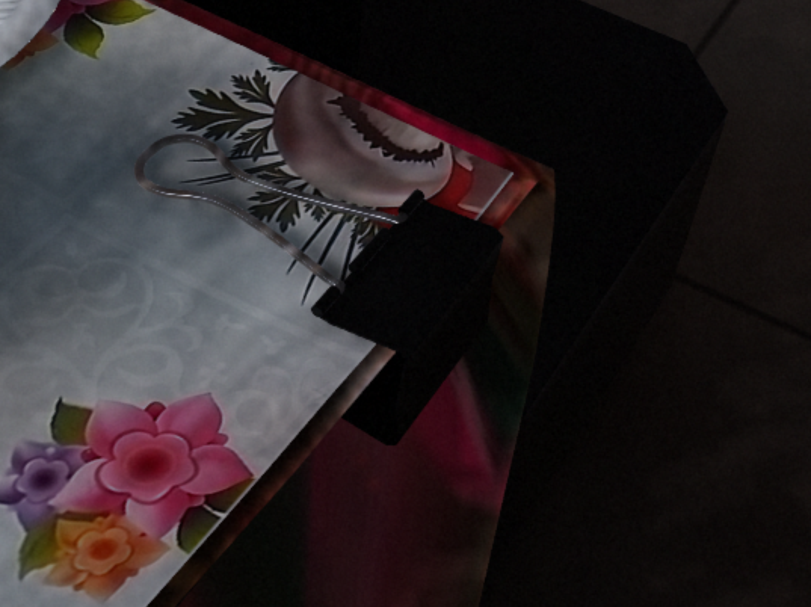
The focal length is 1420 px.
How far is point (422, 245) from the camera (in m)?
0.37
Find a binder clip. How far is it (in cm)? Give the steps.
Location: (431, 266)
Endpoints: (167, 136), (463, 356)
Apparent size = sqrt((463 - 167)^2 + (356 - 136)^2) = 369 px
Real size: about 10.0 cm
Depth = focal length * real size / apparent size = 1420 * 10.0 / 369 = 38.5 cm
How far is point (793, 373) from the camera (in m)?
1.31
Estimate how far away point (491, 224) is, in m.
0.38
